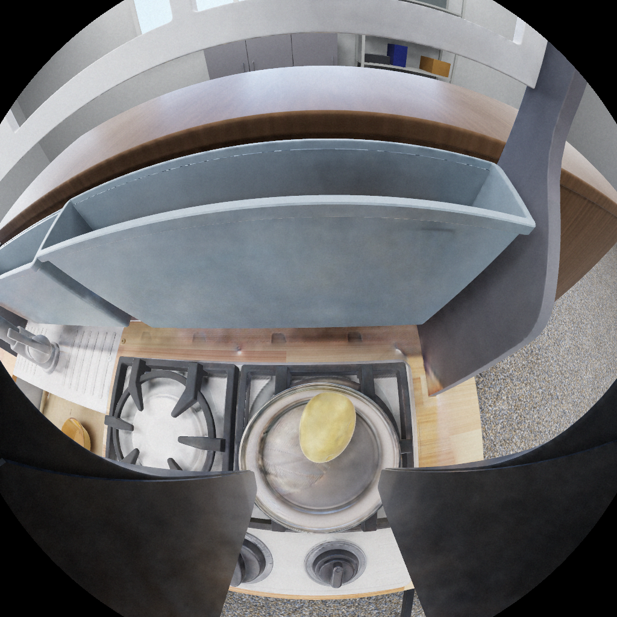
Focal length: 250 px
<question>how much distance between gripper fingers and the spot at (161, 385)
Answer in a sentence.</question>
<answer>Distance is 0.184 metres.</answer>
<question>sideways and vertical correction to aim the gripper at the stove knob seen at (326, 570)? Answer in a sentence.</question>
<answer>Move 0.009 metres right and 0.128 metres down to align with the stove knob seen at (326, 570).</answer>
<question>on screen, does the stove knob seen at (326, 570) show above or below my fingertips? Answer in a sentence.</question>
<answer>The stove knob seen at (326, 570) appears below the fingertips in the image.</answer>
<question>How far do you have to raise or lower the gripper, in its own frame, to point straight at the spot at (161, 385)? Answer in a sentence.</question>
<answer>The gripper's vertical error to the spot at (161, 385), expressed in its own frame, is 0.022 metres down.</answer>
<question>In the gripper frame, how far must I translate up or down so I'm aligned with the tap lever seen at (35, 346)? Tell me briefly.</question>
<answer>Around 0.009 metres up, I think.</answer>
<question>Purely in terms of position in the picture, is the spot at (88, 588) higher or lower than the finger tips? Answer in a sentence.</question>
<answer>In the picture, the spot at (88, 588) appears lower than the finger tips.</answer>
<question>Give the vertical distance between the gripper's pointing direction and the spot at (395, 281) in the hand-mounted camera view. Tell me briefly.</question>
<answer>0.074 metres up in the tool frame.</answer>
